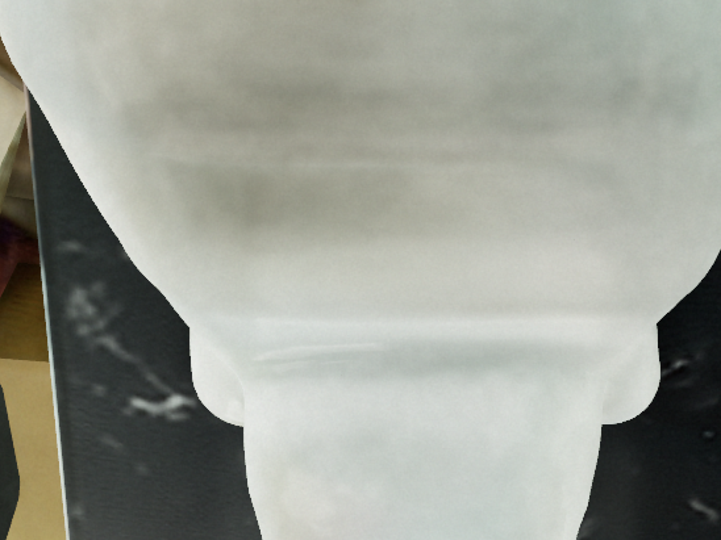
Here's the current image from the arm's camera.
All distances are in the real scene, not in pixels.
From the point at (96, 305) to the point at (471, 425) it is 0.090 m.
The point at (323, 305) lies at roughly 0.143 m from the camera.
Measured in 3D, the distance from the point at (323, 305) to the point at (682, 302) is 0.096 m.
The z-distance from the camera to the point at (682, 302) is 0.210 m.
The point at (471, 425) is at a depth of 0.166 m.
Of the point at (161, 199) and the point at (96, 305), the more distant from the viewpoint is the point at (96, 305).
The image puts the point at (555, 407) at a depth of 0.171 m.
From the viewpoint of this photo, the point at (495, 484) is 0.166 m away.
